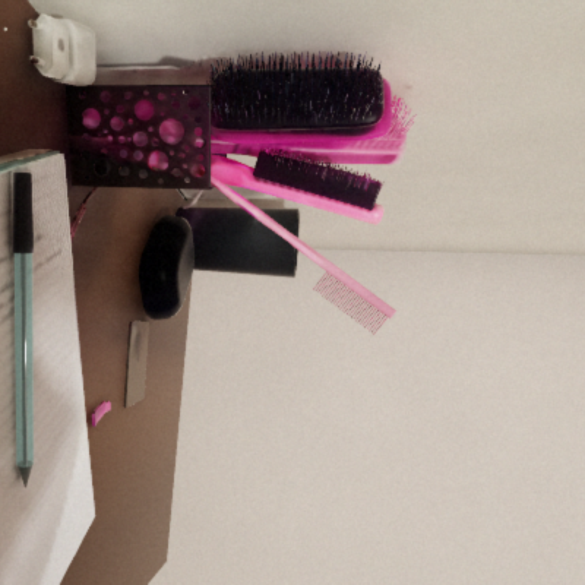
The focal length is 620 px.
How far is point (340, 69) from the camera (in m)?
0.413
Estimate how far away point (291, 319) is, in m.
1.071
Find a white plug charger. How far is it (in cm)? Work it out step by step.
Location: (59, 40)
Edges: (61, 19), (61, 81)
Apparent span = 81 − 19 = 62 px
Physical span ≈ 3.7 cm
Depth = focal length × physical span ÷ apparent span = 620 × 3.7 ÷ 62 = 37.0 cm
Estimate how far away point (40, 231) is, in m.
0.353
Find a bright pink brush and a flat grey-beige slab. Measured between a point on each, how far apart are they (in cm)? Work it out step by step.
Bright pink brush: pixel (351, 204), depth ≈ 43.1 cm
Flat grey-beige slab: pixel (135, 386), depth ≈ 62.8 cm
Difference in the image plane ≈ 23.4 cm
Depth difference = 62.8 − 43.1 = 19.7 cm
Total distance = √(difference in the image plane² + depth difference²) = √(23.4² + 19.7²) = 30.6 cm
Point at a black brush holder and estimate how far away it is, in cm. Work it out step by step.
Location: (97, 170)
Edges: (68, 137), (210, 137)
Apparent span = 210 − 68 = 142 px
Physical span ≈ 10.2 cm
Depth = focal length × physical span ÷ apparent span = 620 × 10.2 ÷ 142 = 44.5 cm
